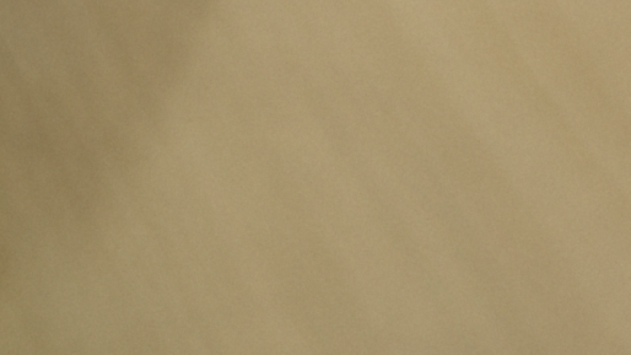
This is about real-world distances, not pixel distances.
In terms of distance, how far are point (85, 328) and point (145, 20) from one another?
40mm

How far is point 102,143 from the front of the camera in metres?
0.146

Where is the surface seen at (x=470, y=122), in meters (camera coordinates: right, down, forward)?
(0.017, -0.006, 0.120)

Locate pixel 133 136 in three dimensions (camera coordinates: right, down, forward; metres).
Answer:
(-0.023, -0.005, 0.144)

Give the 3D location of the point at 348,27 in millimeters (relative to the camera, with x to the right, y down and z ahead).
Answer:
(4, -17, 129)

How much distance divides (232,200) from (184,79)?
0.017 meters

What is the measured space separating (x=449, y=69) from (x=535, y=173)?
1.5cm

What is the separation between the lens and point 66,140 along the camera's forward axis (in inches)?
5.88

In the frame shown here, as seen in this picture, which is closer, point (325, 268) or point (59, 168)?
point (325, 268)

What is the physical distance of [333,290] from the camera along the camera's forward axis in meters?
0.128

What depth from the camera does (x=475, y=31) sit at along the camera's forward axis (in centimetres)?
12.1

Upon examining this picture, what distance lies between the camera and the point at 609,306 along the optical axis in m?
0.112

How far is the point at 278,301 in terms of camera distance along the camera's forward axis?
0.131 metres

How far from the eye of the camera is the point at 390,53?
4.95 inches

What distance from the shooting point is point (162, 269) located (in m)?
0.140

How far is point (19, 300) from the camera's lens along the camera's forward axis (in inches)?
5.98

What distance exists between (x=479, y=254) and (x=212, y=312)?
35mm

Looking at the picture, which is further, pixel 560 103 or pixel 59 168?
pixel 59 168
